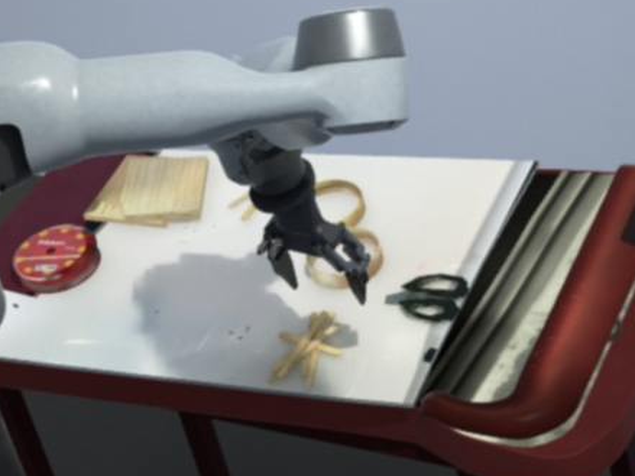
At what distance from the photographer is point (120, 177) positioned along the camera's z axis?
3.303 metres

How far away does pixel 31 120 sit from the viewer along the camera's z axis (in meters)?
2.305

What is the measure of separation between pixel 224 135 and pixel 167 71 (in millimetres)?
79

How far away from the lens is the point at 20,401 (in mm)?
3305

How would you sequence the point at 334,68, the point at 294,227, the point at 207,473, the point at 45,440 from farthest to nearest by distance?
1. the point at 45,440
2. the point at 207,473
3. the point at 294,227
4. the point at 334,68

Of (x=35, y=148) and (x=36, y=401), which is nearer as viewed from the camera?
(x=35, y=148)

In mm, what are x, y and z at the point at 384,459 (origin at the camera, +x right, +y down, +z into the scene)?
(100, 331, 3829)

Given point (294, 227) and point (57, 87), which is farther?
point (294, 227)

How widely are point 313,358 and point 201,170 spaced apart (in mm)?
413

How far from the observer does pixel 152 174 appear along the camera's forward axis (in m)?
3.272

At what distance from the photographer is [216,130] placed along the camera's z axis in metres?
2.319

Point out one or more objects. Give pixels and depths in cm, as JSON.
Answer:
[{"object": "wooden panel", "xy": [172, 193], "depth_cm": 322.9}, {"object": "red ribbon spool", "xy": [65, 261], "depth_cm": 315.6}, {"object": "black scissors", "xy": [411, 292], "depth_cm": 299.0}, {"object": "yellow tape roll", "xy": [358, 213], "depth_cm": 311.8}]

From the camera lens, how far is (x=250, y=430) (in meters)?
3.948

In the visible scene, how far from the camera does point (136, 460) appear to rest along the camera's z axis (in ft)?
12.965

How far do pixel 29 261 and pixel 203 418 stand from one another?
23.92 inches

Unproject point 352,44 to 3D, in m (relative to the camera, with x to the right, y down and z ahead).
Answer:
(0.031, -0.173, 2.289)

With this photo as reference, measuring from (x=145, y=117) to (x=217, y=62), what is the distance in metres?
0.083

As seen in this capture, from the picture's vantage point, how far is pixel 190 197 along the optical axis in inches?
126.51
